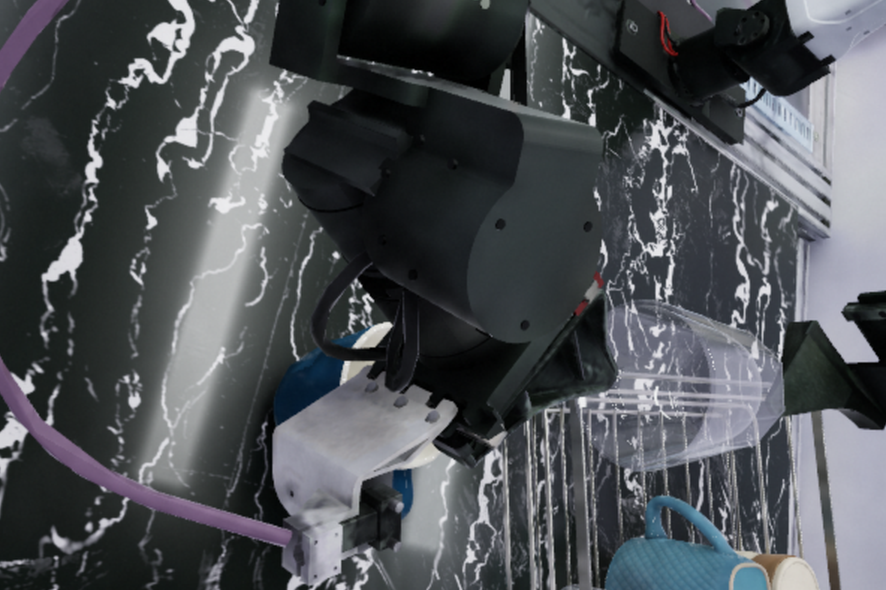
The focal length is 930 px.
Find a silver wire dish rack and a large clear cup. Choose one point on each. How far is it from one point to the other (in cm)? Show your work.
Silver wire dish rack: pixel (584, 575), depth ≈ 58.5 cm
Large clear cup: pixel (659, 385), depth ≈ 52.3 cm
Offset in the image plane ≈ 13.3 cm
Depth offset = 58.5 - 52.3 = 6.2 cm
Straight-line distance = √(offset in the image plane² + depth offset²) = √(13.3² + 6.2²) = 14.7 cm
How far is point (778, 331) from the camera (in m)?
1.01
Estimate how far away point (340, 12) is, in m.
0.31
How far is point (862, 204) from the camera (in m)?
1.13
